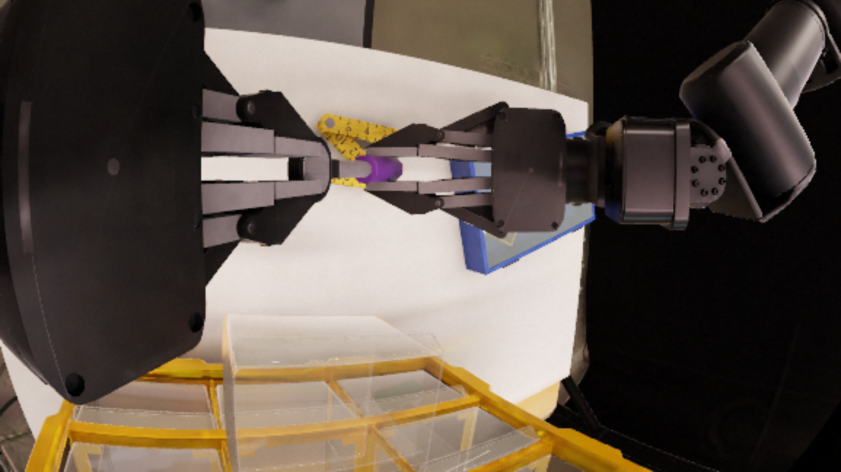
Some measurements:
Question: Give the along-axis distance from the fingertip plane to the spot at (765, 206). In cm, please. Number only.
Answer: 9.8

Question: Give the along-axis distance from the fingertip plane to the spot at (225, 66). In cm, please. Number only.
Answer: 12.0

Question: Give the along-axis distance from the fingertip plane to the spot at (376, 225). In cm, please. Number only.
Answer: 23.4

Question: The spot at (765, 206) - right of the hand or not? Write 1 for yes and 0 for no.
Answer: 1

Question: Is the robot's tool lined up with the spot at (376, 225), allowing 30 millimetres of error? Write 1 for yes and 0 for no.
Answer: 0

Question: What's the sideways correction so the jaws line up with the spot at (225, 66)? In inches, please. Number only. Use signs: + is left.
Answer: +6.1

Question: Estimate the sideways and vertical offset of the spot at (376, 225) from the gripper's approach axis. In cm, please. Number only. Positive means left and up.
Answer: [+4.2, -5.8]

